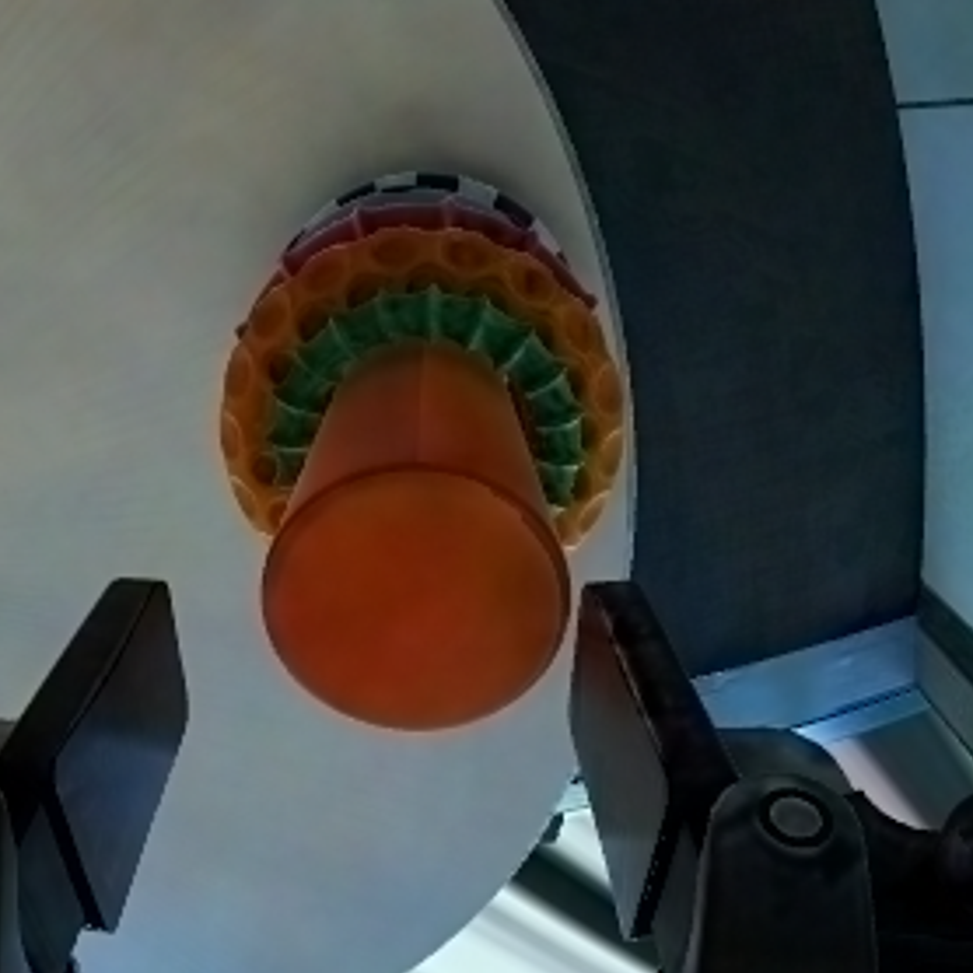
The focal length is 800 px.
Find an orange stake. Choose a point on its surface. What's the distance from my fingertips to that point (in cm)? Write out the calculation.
Where the fingertips would meet: pixel (373, 638), depth ≈ 9.8 cm
Orange stake: pixel (414, 600), depth ≈ 9.8 cm
Ahead = object depth - fingertip depth = 9.8 - 9.8 = 0.0 cm
Right of the fingertips ≈ 0.5 cm
Down from the fingertips ≈ -0.5 cm
Straight-line distance = √(ahead² + right² + down²) = √(0.0² + 0.5² + (-0.5)²) = 0.7 cm
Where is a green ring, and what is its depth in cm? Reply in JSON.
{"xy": [344, 334], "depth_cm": 14.8}
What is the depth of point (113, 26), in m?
0.246
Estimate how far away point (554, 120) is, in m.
0.255
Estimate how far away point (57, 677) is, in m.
0.070
